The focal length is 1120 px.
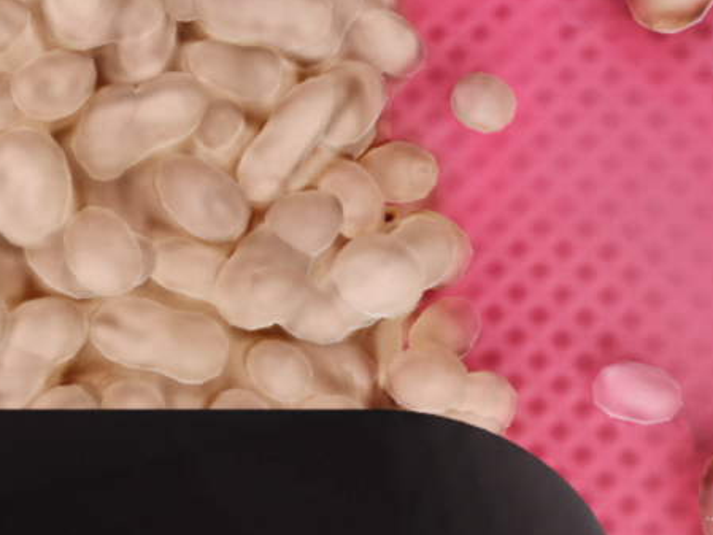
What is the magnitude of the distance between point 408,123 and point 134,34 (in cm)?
5.7

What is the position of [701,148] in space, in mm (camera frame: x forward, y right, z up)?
(212, 64, 22)

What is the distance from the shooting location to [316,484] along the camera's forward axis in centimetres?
2.2

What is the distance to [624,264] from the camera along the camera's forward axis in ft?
0.694

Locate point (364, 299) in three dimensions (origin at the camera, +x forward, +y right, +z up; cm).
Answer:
(19.1, 0.1, -0.5)

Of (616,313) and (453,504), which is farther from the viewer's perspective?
(616,313)

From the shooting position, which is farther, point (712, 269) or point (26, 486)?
point (712, 269)

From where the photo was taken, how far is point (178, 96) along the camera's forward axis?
0.192 metres

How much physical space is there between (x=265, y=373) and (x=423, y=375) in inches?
1.05

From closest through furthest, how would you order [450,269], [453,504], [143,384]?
[453,504]
[143,384]
[450,269]

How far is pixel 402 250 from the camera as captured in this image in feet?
0.629

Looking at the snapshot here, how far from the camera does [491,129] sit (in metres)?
0.210

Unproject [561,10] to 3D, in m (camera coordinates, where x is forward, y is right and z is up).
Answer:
(0.218, 0.040, 0.050)

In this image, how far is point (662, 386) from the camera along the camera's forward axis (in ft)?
0.660

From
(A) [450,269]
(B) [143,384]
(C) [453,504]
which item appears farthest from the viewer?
(A) [450,269]

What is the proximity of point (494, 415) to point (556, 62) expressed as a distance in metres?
0.069

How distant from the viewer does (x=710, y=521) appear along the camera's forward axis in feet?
0.636

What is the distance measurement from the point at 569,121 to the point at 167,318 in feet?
0.283

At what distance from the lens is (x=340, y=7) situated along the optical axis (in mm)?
206

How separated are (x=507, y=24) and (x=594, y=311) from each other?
0.191ft

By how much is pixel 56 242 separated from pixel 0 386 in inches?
1.00

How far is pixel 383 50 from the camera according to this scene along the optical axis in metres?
0.210
